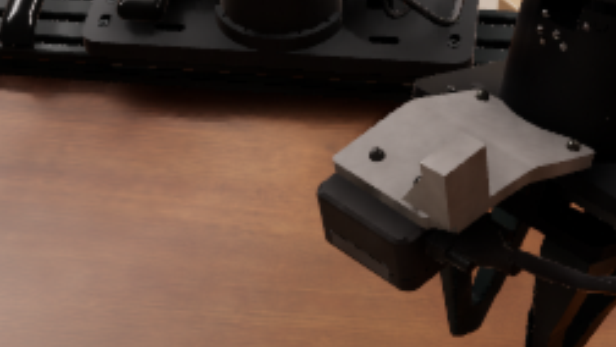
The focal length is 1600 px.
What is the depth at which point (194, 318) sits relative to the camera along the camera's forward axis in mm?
713

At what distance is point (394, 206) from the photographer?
51.6cm

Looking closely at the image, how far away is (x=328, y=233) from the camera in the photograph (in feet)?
1.77

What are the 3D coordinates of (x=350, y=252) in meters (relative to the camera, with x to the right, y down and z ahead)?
(0.014, 0.026, 0.534)

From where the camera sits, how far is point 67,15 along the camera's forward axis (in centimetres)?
85.4

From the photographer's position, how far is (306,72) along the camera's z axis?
0.81m

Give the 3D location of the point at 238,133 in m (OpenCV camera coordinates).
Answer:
(-0.035, -0.020, 0.805)

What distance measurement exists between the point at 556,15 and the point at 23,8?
37.6 centimetres

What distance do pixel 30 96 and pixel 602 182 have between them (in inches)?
15.23

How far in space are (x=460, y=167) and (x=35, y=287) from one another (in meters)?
0.30

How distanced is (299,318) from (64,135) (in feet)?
0.58

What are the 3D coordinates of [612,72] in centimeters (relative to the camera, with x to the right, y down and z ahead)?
(10.1, -3.4, 53.2)

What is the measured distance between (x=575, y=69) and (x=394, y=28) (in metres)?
0.28

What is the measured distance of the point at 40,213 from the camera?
76.7 centimetres

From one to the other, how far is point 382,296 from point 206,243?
89mm

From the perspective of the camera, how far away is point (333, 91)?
818 millimetres

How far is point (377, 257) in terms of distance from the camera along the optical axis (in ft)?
1.71

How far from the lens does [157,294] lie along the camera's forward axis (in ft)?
2.38
